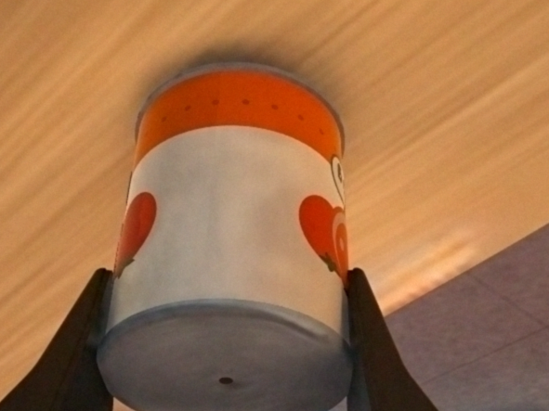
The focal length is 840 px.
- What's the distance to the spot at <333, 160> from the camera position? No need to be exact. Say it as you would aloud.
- seventeen centimetres
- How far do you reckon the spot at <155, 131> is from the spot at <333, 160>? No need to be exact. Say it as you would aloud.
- four centimetres
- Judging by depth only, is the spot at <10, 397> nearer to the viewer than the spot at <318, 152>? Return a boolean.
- true
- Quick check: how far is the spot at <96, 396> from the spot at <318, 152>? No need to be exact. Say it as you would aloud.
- six centimetres
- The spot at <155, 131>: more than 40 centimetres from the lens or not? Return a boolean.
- false
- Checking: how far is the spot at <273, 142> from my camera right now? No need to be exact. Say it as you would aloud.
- sixteen centimetres
